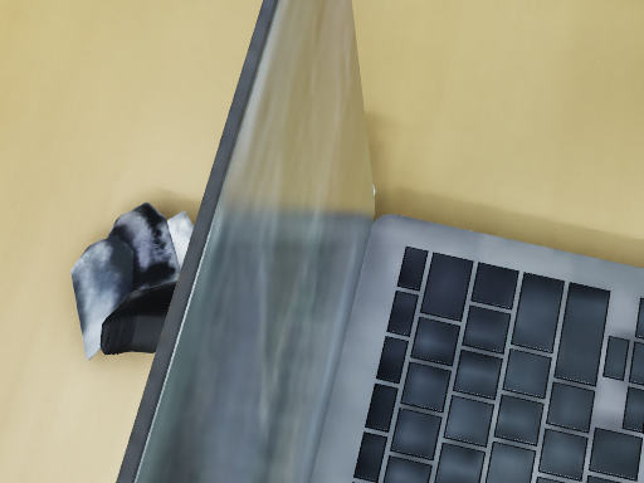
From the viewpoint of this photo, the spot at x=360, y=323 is 69.7cm away.
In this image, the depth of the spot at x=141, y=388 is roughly 69.3cm.
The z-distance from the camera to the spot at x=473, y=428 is 67.6cm.
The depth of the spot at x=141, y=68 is 77.4cm.
